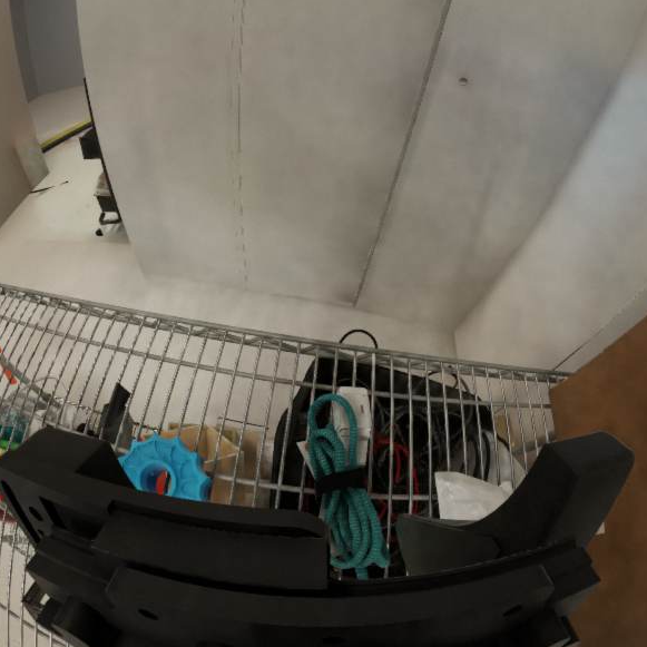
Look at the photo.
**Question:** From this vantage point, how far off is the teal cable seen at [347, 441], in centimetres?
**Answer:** approx. 24.9 centimetres

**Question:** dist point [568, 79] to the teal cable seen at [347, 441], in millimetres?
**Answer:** approx. 854 millimetres

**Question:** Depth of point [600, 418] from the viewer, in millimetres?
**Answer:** approx. 243 millimetres

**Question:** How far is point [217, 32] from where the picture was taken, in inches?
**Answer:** approx. 19.7 inches

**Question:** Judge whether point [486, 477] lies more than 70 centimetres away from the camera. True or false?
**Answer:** false

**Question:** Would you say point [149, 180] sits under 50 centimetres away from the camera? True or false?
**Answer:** false

